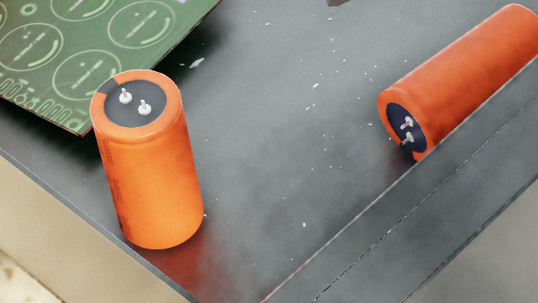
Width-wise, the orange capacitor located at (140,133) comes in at 35mm.
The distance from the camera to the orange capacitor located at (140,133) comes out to 670mm.
